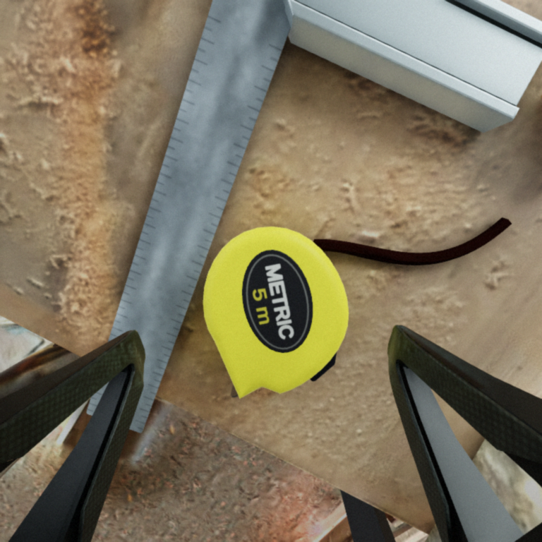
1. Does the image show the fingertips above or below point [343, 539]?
The fingertips appear above point [343, 539] in the image.
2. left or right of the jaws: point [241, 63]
The lateral correction needed for point [241, 63] is to the left.
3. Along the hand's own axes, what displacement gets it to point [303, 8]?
The end effector reaches point [303, 8] with its fingertips after moving 1.8 centimetres right, 11.7 centimetres up and 9.3 centimetres forward.
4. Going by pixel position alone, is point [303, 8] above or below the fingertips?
In the image, point [303, 8] is above the fingertips.
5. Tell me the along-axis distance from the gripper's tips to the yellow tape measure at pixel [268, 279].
The gripper's remaining advance to be level with the yellow tape measure at pixel [268, 279] is 3.4 centimetres.
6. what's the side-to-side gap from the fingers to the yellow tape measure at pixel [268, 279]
The TCP must translate sideways to align with the yellow tape measure at pixel [268, 279], by 0.2 centimetres right.
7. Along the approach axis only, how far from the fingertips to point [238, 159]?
Counting only the direction the gripper points, point [238, 159] is ahead of the jaw tips by 8.2 centimetres.
